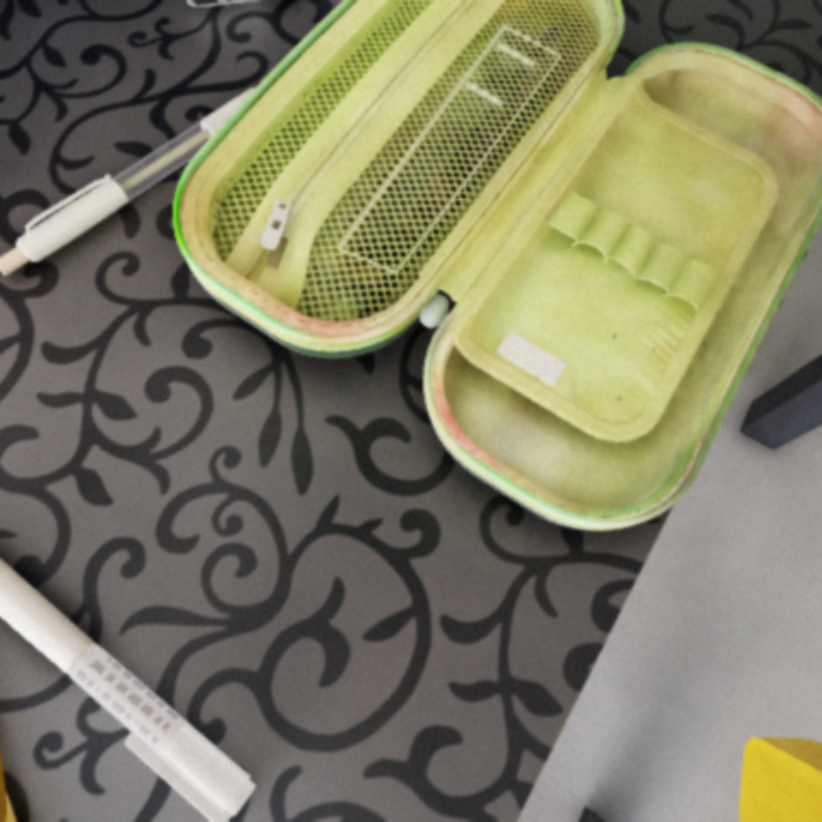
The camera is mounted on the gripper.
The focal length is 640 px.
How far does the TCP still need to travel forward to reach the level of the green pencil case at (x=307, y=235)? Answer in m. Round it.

Along where the gripper points, the separation between its tips and the green pencil case at (x=307, y=235) is 0.17 m.

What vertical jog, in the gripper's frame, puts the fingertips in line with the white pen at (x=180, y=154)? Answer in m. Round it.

The TCP, moving up or down in the gripper's own frame to center on the white pen at (x=180, y=154), needs to go 0.12 m up.

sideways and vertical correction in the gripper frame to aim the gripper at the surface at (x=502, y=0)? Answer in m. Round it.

The alignment correction needed for the surface at (x=502, y=0) in the end effector's frame is 0.04 m right and 0.19 m up.

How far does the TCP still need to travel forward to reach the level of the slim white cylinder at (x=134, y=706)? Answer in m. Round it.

Along where the gripper points, the separation between its tips and the slim white cylinder at (x=134, y=706) is 0.10 m.

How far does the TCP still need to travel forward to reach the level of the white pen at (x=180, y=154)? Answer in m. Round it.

Along where the gripper points, the separation between its tips and the white pen at (x=180, y=154) is 0.21 m.

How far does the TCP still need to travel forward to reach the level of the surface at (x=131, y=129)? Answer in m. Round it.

Along where the gripper points, the separation between its tips and the surface at (x=131, y=129) is 0.23 m.

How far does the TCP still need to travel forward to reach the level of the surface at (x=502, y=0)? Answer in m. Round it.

Along where the gripper points, the separation between its tips and the surface at (x=502, y=0) is 0.24 m.

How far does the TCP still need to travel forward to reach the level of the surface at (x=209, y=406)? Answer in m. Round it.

Along where the gripper points, the separation between its tips and the surface at (x=209, y=406) is 0.16 m.

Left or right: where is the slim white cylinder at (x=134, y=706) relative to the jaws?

In the photo, the slim white cylinder at (x=134, y=706) is found to the left of the gripper.

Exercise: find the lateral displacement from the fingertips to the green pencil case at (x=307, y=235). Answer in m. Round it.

The side-to-side move that centers the gripper on the green pencil case at (x=307, y=235) is 0.03 m left.

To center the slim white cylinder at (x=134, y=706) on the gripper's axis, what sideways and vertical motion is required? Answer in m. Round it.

To center the slim white cylinder at (x=134, y=706) on the tool axis, the gripper moves 0.08 m left and 0.06 m down.

